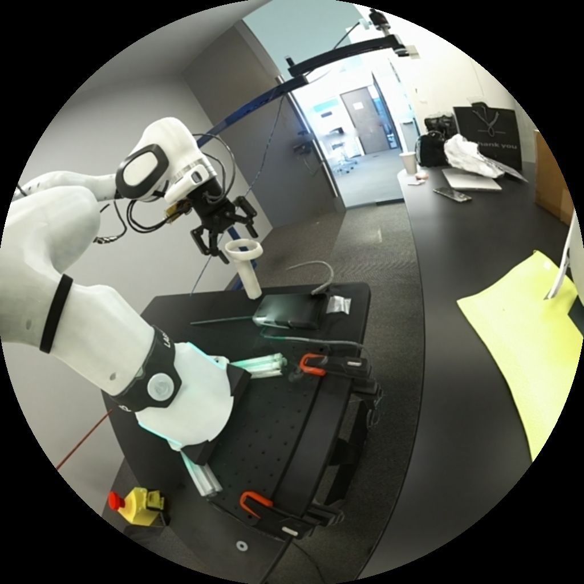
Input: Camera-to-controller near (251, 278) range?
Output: Approx. 469 millimetres.
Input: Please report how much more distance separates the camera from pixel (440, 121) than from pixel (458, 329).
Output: Approx. 341 millimetres.
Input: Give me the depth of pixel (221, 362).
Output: Approx. 314 millimetres.
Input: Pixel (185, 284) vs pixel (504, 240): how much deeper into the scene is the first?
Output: Approx. 1682 millimetres.
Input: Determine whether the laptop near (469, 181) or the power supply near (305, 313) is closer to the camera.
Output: The power supply.
